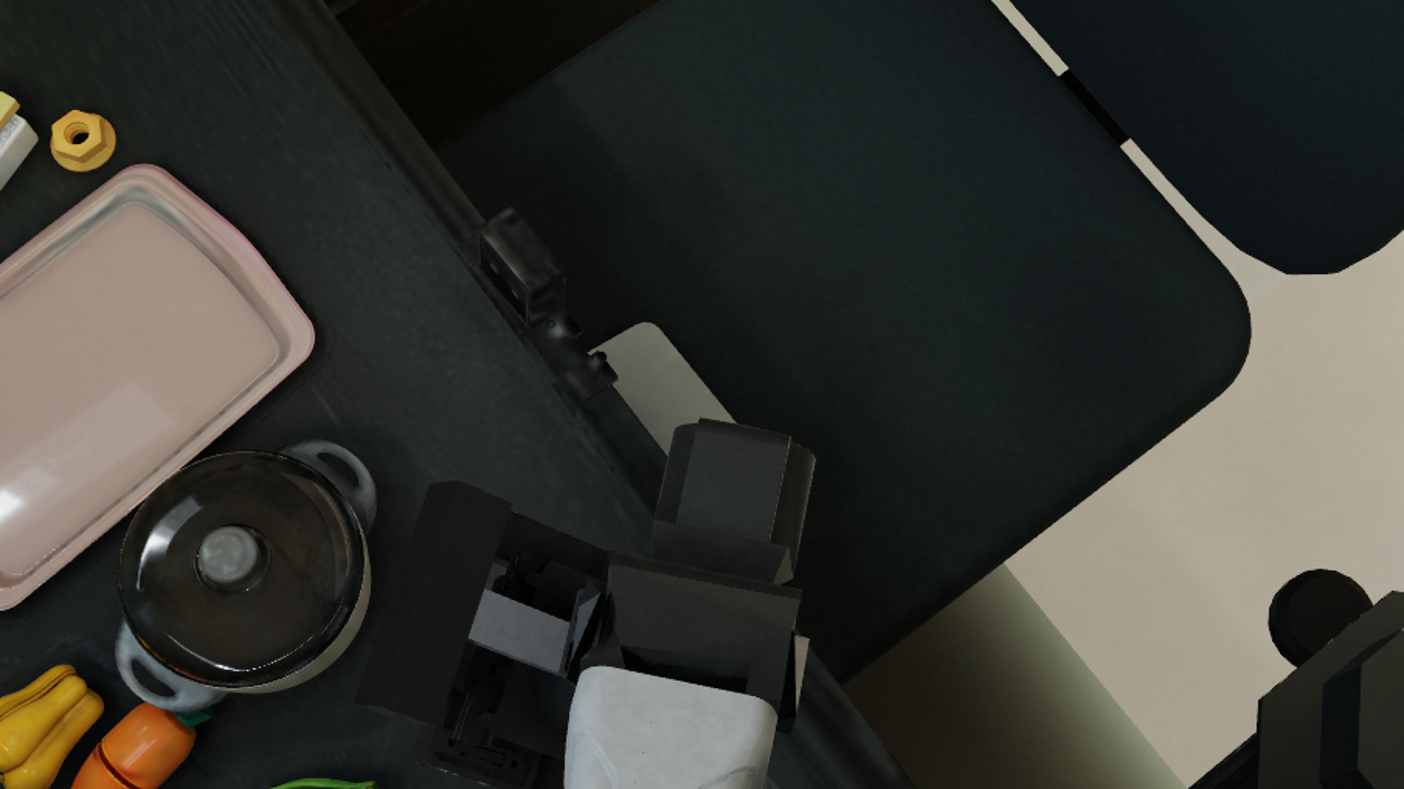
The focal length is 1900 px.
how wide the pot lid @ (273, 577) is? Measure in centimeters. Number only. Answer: 11.5
